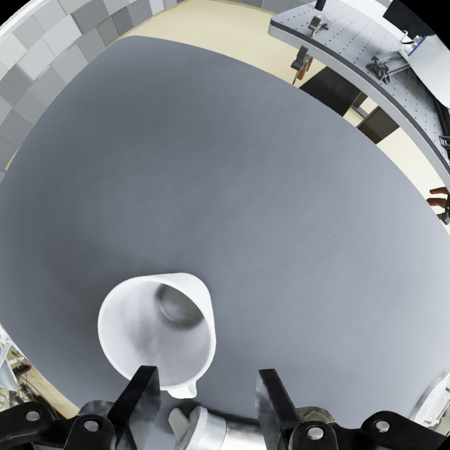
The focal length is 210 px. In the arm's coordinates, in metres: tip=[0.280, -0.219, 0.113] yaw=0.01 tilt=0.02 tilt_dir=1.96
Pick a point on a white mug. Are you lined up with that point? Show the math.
White mug: pixel (135, 324)
Where the gripper would land: (210, 345)
Error right in the image ≈ -0.072 m
Error up in the image ≈ -0.008 m (measured in the arm's xy plane; from this camera angle, the point appears above the landing spot)
Image right, in the arm's axes = (cos(yaw), sin(yaw)) = (cos(0.01), sin(0.01)) = (1.000, 0.010)
Image up, in the arm's axes = (-sin(yaw), cos(yaw)) = (-0.010, 1.000)
Move = error right · image right + error up · image up = -0.072 · (1.000, 0.010) + (-0.008) · (-0.010, 1.000) = (-0.072, -0.009) m
Goal = tip + move = (0.280, -0.219) + (-0.072, -0.009) = (0.208, -0.228) m
Distance to move = √((-0.072)² + (-0.009)²) = 0.073 m
Lined up (within 0.02 m)? 0.073 ≥ 0.02, so no
